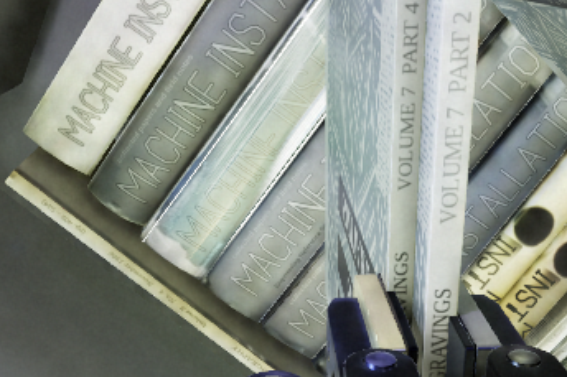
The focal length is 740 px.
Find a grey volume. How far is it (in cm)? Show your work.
Position in the image: (178, 132)
Opposite edges: (178, 49), (242, 95)
Apparent size = sqrt((242 - 178)**2 + (95 - 49)**2) = 79 px
Real size ~ 3.9 cm
Distance = focal length * real size / apparent size = 740 * 3.9 / 79 = 36.5 cm
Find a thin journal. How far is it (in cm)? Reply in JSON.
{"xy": [445, 129], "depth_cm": 12.6}
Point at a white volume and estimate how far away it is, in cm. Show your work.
Position in the image: (98, 73)
Opposite edges: (93, 14), (164, 61)
Apparent size = sqrt((164 - 93)**2 + (61 - 14)**2) = 85 px
Real size ~ 4.1 cm
Distance = focal length * real size / apparent size = 740 * 4.1 / 85 = 35.7 cm
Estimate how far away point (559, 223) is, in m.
0.422
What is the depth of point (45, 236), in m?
0.555
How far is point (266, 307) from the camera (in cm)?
42.7
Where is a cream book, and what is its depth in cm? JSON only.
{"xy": [559, 270], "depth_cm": 42.9}
